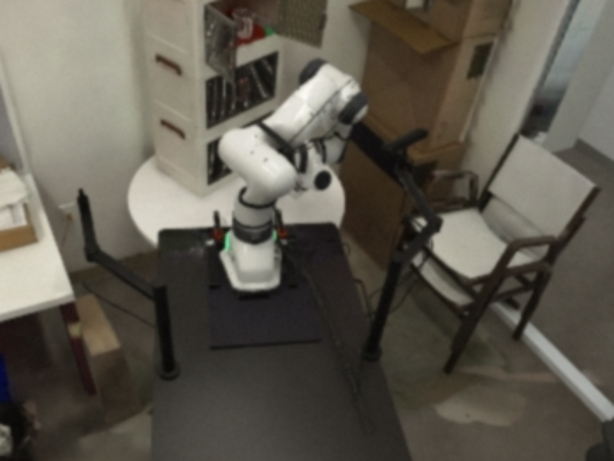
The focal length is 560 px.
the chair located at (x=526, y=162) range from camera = 2.56 meters
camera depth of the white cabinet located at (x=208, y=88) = 2.03 meters
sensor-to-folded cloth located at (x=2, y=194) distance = 2.04 meters
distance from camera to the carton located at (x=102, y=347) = 2.02 meters
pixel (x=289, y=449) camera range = 1.29 meters
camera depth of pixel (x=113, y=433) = 2.26 meters
